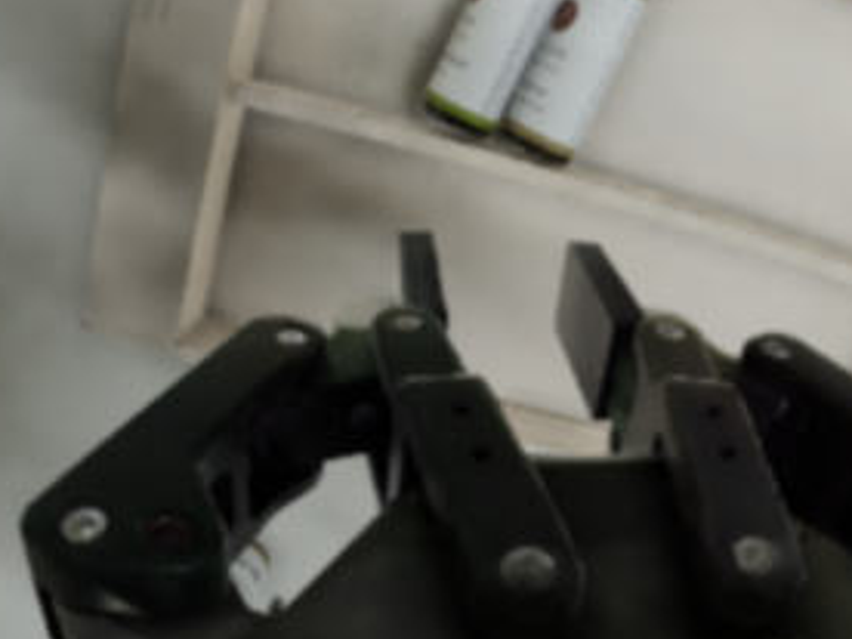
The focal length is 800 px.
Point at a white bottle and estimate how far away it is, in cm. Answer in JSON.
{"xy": [563, 106], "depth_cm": 22.3}
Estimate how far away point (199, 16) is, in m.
0.232
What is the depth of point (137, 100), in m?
0.241
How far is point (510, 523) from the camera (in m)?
0.079
